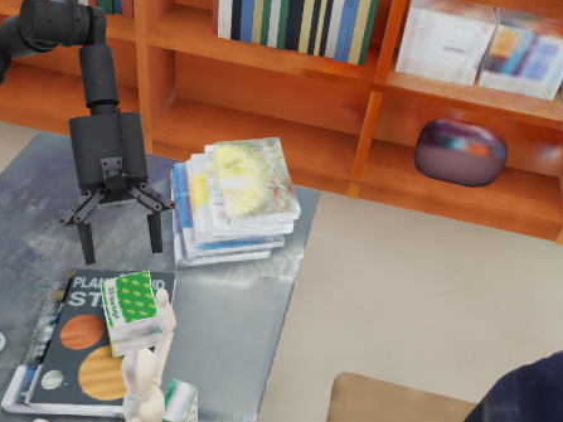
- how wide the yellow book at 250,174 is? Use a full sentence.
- The yellow book at 250,174 is roughly 5.0 inches across.
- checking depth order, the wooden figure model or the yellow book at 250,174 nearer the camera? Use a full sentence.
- Between the wooden figure model and the yellow book at 250,174, the lens is nearest to the wooden figure model.
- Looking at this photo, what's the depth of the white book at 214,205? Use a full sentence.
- The scene depth at the white book at 214,205 is 41.9 inches.
